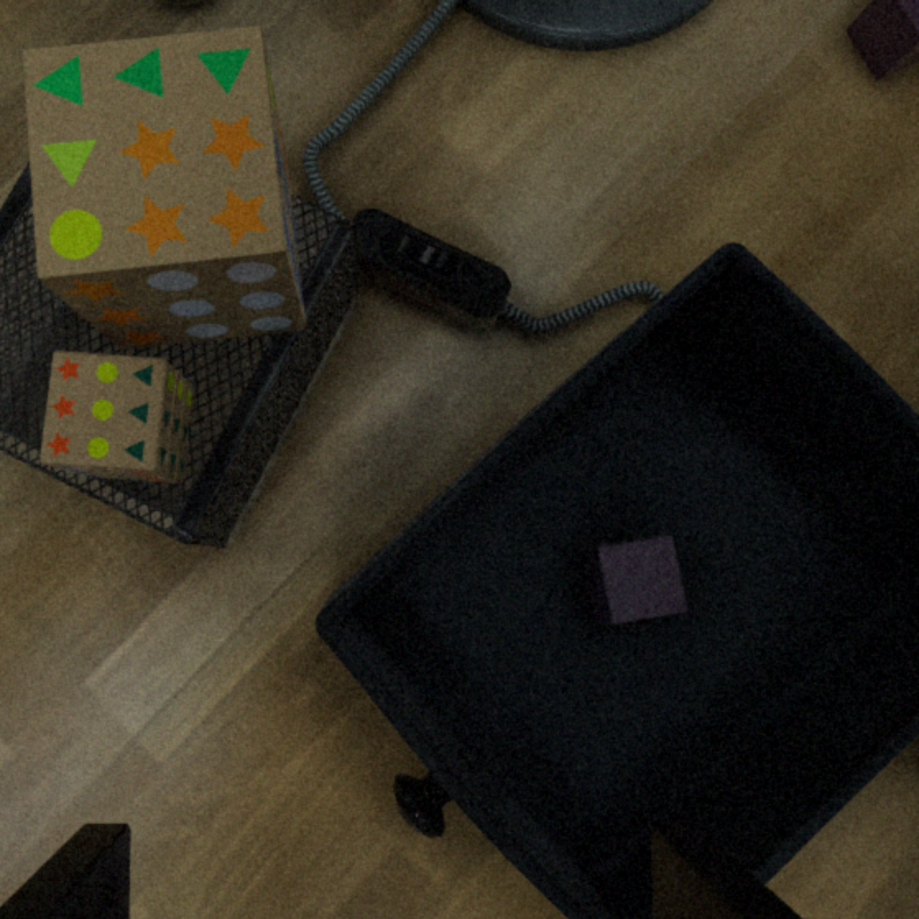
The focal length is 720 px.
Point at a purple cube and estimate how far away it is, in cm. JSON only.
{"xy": [645, 577], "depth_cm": 23.4}
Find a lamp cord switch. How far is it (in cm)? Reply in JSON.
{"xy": [477, 301], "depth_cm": 26.3}
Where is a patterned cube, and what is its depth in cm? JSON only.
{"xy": [153, 122], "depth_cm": 16.4}
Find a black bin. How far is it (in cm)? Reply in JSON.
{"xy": [766, 717], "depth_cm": 24.3}
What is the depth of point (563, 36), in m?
0.288
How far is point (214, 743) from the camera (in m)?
0.261
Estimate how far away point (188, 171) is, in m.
0.163
